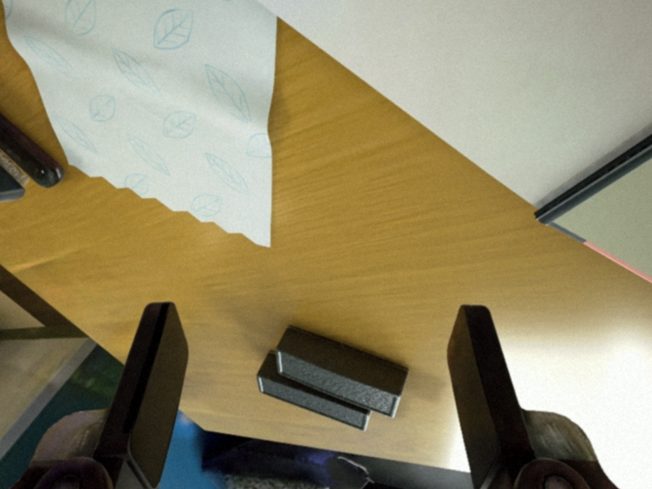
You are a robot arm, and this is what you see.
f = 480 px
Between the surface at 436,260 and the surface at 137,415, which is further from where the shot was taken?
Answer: the surface at 436,260
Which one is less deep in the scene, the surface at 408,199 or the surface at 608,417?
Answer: the surface at 408,199
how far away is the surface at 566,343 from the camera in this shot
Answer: 33.0 centimeters
